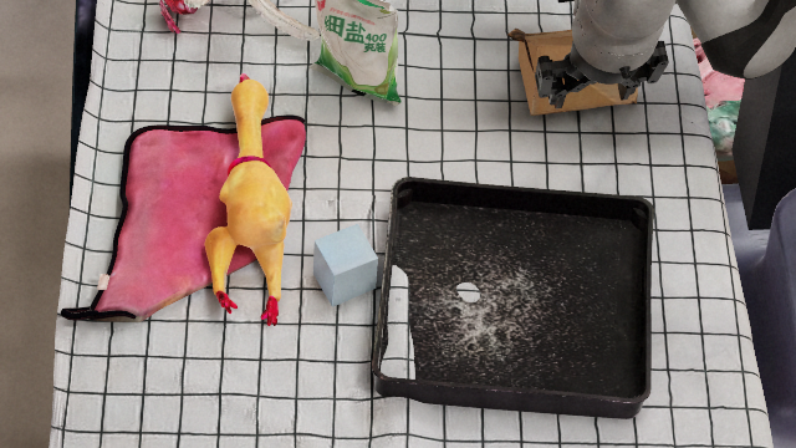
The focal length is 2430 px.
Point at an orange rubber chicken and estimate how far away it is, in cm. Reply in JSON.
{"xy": [254, 198], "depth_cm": 252.3}
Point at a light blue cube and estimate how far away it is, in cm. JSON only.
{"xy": [337, 261], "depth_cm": 250.2}
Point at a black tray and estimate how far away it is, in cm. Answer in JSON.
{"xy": [570, 329], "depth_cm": 251.2}
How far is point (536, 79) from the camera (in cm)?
258.7
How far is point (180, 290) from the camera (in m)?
2.522
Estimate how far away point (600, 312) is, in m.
2.527
